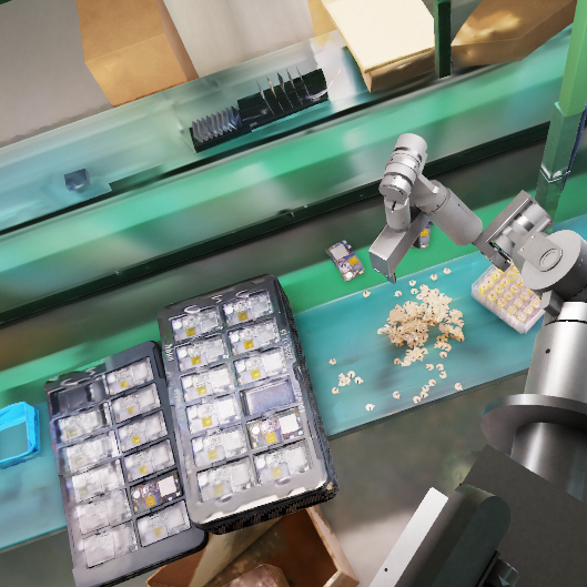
1. Check which of the spot at [115, 484] and the spot at [159, 294] is farther from the camera.
the spot at [159, 294]
2. The dark circuit board at [273, 429] is how far from the camera in metres?
about 1.67 meters
3. The spot at [38, 423] or the spot at [563, 306], which one's closer?
the spot at [563, 306]
4. Depth of the spot at [14, 317] from the viewer in metres?
about 2.14 meters
5. Let me know the depth of the spot at [112, 324]. Use metres.
about 2.07 meters
6. Give me the range from the camera to the spot at [54, 296]. Use metres.
about 2.15 meters
7. What is the true 3D distance from the dark circuit board at [273, 429] to the spot at [14, 317] in metres?
about 0.96 meters
